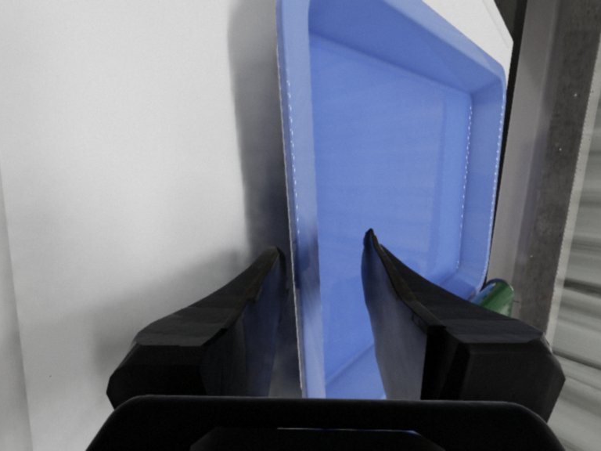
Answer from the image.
Q1. Say the depth of the spot at pixel column 504, row 89. Measure in centimeters. Digits only.
A1. 28.3

Q2. The spot at pixel column 338, row 266 or the spot at pixel column 233, row 26: which one is nearer the camera?
A2. spot at pixel column 233, row 26

Q3. What's the 3D distance the spot at pixel column 314, row 181 to the spot at pixel column 346, row 241? Measure in centimeters. Digits only.
A3. 7.9

Q4. What's the camera depth reading for the spot at pixel column 346, row 241? Measure in centimeters. Digits only.
A4. 17.8

Q5. What is the depth value of the spot at pixel column 314, row 181? Measure in centimeters. Digits only.
A5. 11.0

Q6. What's the distance from my viewpoint to the spot at pixel column 175, row 240? Measure in centimeters. Digits only.
A6. 10.9

